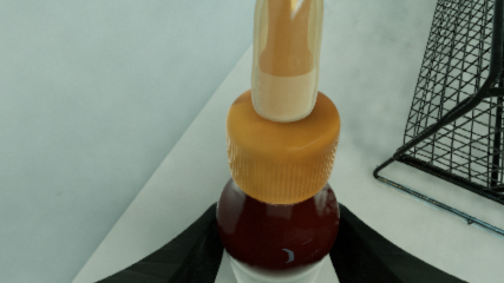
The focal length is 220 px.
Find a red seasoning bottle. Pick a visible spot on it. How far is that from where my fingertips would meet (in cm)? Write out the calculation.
Where the fingertips would meet: pixel (276, 218), depth ≈ 11.5 cm
Red seasoning bottle: pixel (268, 267), depth ≈ 7.1 cm
Ahead = object depth - fingertip depth = 7.1 - 11.5 = -4.4 cm
Right of the fingertips ≈ -0.4 cm
Down from the fingertips ≈ 0.1 cm
Total distance = √(ahead² + right² + down²) = √((-4.4)² + (-0.4)² + 0.1²) = 4.4 cm
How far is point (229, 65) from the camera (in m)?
0.243
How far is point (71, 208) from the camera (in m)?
0.135
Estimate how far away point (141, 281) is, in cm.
5.5
